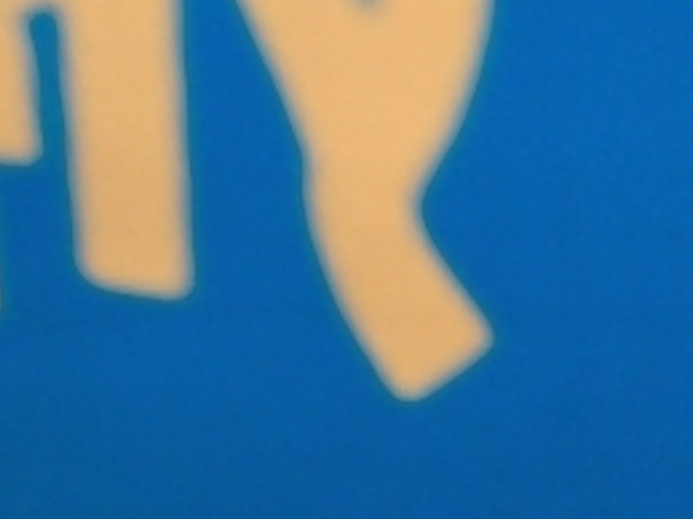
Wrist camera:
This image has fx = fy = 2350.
Q1. How far are the spot at pixel (175, 399) and the spot at pixel (536, 97) from each other? Measure in centimeters. Roughly is fine. Digits only.
A1. 2

Q2. Find the distance between the spot at pixel (76, 218) and the camera. Measure in centimeters. Roughly is fine. Digits only.
A2. 8

Q3. Find the real distance, not the image one, between the spot at pixel (44, 504) and the spot at pixel (603, 378). Measure in centimeters. Roughly is fine. Digits only.
A3. 2

Q4. How far does the spot at pixel (175, 399) lie from the point of view of this shot? Measure in centimeters. Roughly is fine. Digits only.
A4. 8

Q5. Estimate how far from the lens the spot at pixel (44, 504) is. Measure in centimeters. Roughly is fine. Digits only.
A5. 9

Q6. The spot at pixel (603, 378) — depth? Measure in centimeters. Roughly is fine. Digits only.
A6. 8

